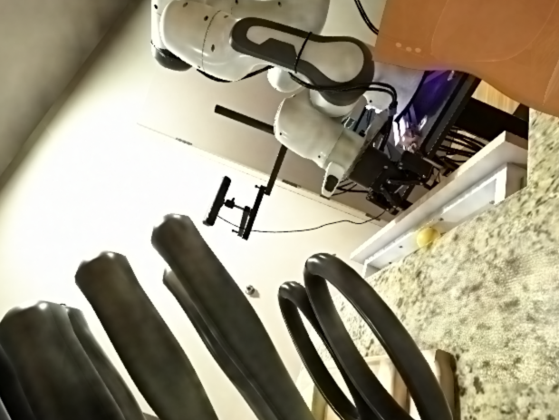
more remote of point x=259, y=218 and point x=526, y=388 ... point x=259, y=218
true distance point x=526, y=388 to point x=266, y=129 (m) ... 1.2
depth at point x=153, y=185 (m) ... 2.1
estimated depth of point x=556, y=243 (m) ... 0.3
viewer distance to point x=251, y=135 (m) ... 2.4
